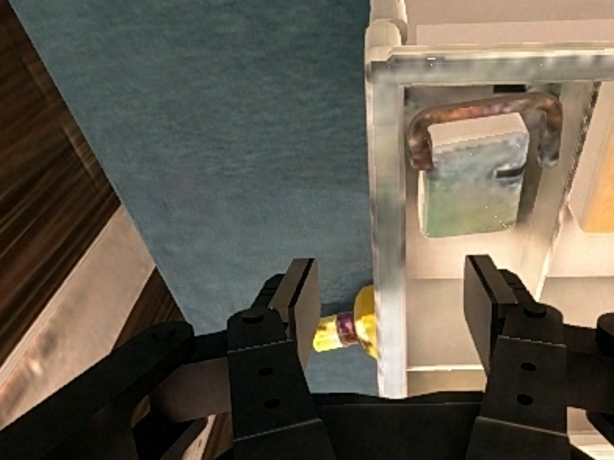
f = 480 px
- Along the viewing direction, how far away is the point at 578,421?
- ~18.3 cm.
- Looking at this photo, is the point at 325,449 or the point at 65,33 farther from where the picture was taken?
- The point at 65,33.
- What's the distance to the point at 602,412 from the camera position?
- ~9.6 cm.
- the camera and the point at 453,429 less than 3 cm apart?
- No.
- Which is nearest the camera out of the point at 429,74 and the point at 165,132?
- The point at 429,74.
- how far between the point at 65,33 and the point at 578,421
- ~38.0 cm.
